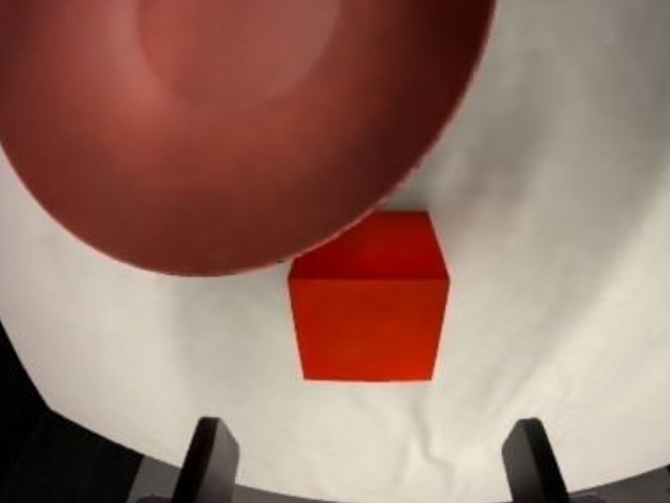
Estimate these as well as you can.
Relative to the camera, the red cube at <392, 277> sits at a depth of 4.5 inches.
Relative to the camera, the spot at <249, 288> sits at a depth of 7.5 inches.
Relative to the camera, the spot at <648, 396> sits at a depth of 9.5 inches.
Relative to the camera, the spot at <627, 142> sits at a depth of 5.0 inches.
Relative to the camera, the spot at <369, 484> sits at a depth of 12.9 inches.
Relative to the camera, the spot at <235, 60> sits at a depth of 4.9 inches.
